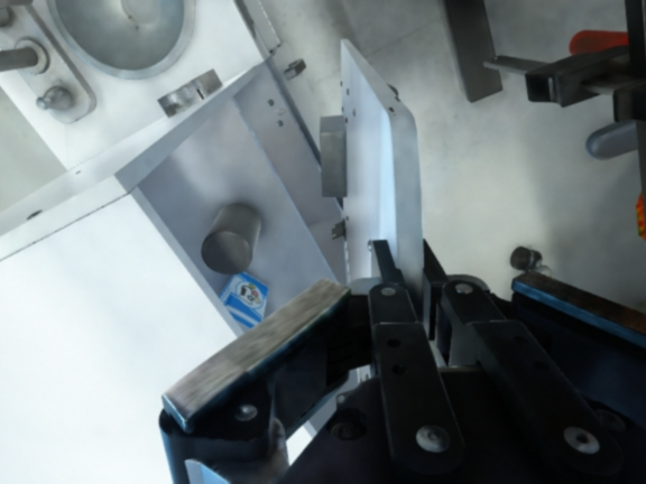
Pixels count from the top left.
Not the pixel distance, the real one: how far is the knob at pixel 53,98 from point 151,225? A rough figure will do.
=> 40 centimetres
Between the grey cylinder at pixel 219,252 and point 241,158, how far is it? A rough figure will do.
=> My estimate is 9 centimetres.
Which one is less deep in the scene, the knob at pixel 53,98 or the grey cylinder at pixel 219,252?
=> The grey cylinder.
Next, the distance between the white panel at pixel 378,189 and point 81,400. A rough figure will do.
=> I get 19 centimetres.
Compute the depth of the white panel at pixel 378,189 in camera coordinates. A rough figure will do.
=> Somewhere near 19 centimetres.
